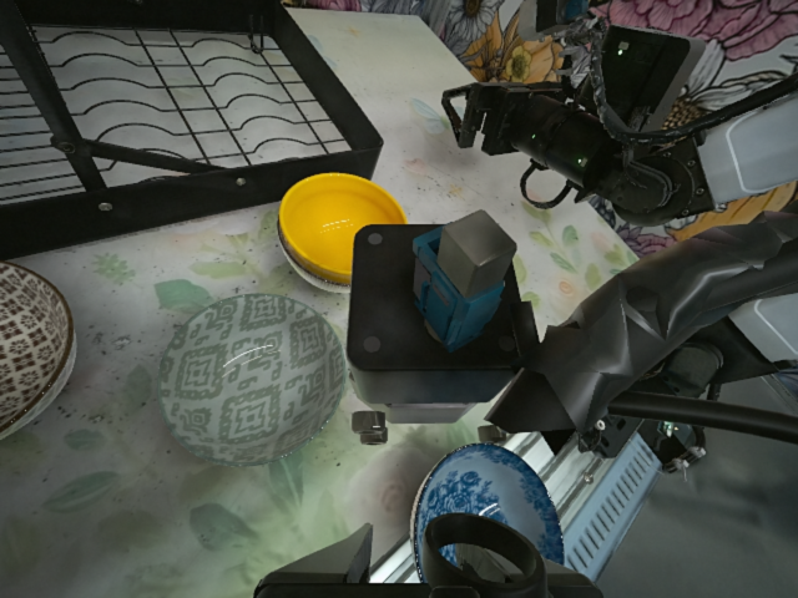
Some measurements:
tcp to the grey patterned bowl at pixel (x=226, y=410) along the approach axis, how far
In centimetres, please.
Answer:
Approximately 9.9 cm
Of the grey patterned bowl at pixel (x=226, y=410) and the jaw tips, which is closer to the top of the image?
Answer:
The grey patterned bowl at pixel (x=226, y=410)
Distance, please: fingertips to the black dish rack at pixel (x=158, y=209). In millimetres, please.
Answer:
Approximately 296 mm
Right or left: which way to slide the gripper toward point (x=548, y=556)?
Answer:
Right
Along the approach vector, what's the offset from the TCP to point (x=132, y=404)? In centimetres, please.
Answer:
Approximately 9.4 cm
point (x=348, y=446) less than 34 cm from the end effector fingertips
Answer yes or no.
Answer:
Yes
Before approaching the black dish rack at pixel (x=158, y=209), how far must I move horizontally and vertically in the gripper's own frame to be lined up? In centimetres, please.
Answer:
20.0 cm to the left, 18.8 cm up
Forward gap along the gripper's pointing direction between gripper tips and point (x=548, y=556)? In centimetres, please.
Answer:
Approximately 10.6 cm
